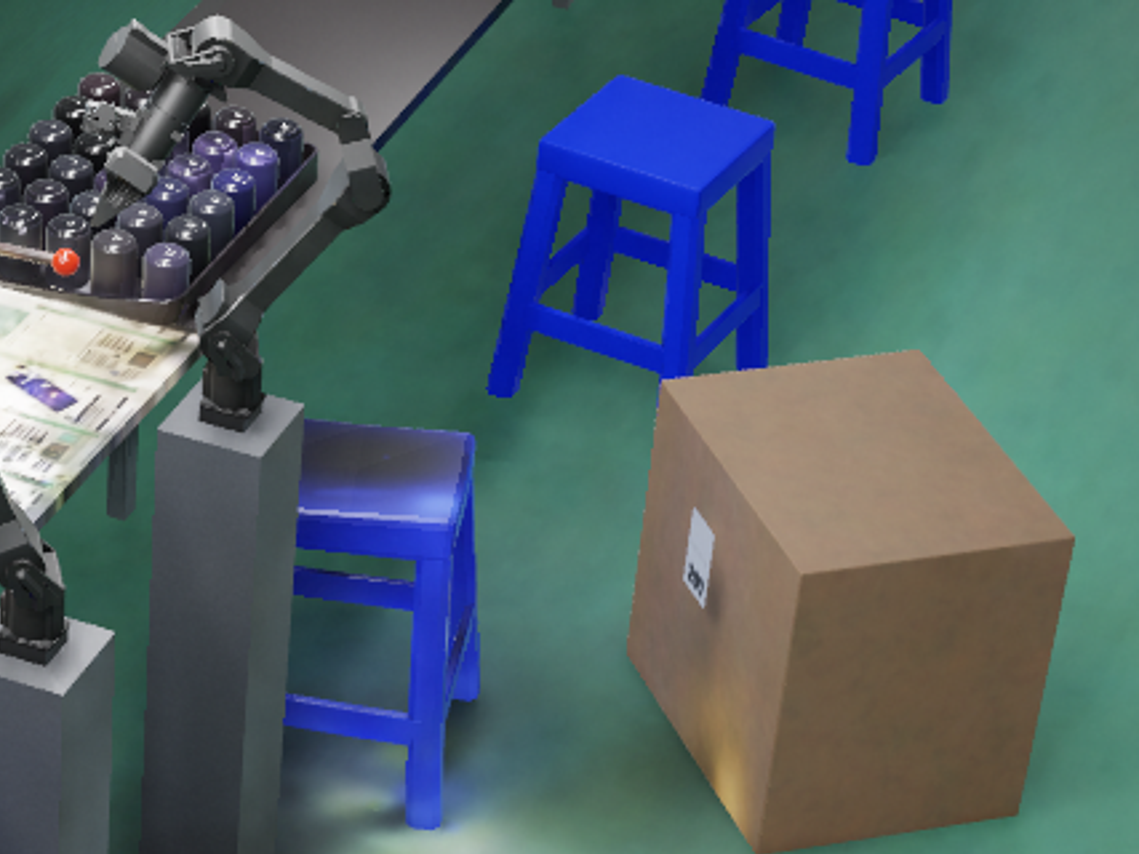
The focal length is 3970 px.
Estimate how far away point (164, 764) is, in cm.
520.0
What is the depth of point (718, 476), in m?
5.421
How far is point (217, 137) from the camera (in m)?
5.323
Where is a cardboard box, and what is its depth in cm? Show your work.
Pixel: (892, 609)
Opposite edges: (822, 360), (880, 837)
Span in pixels = √((880 - 822)² + (837 - 360)²) = 481 px
Real span ≈ 68.2 cm
Distance from the camera = focal length × real span / span in pixels = 3970 × 68.2 / 481 = 562.9 cm
